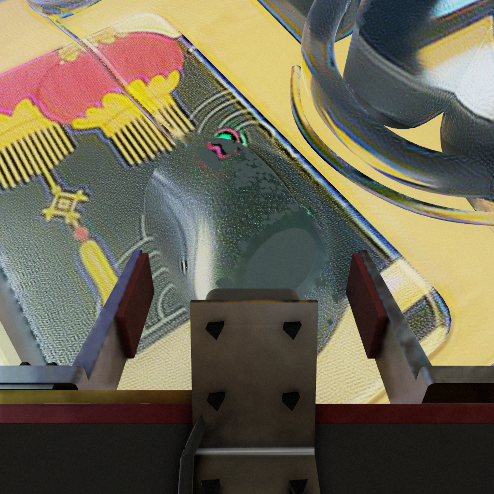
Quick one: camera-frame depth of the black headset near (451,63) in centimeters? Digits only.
21.8
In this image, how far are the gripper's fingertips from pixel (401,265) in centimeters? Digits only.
7.6
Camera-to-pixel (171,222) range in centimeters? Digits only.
19.2
